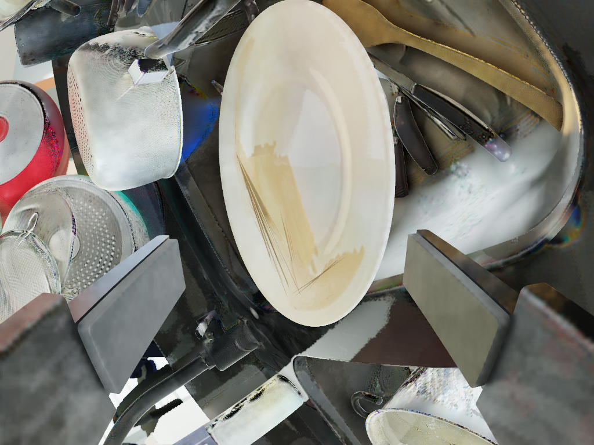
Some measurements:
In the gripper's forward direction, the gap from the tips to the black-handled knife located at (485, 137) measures 126 millimetres.
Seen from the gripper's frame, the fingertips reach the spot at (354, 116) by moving 33 millimetres to the right, 49 millimetres up and 79 millimetres forward.
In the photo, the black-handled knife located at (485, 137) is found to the right of the gripper.
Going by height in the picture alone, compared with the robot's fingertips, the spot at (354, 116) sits higher.
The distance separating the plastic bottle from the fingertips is 328 millimetres.
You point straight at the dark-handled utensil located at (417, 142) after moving 113 millimetres to the right and 36 millimetres up.
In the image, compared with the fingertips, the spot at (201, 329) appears lower.
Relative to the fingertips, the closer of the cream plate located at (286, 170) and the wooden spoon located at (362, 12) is the cream plate.
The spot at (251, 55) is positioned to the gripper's left.
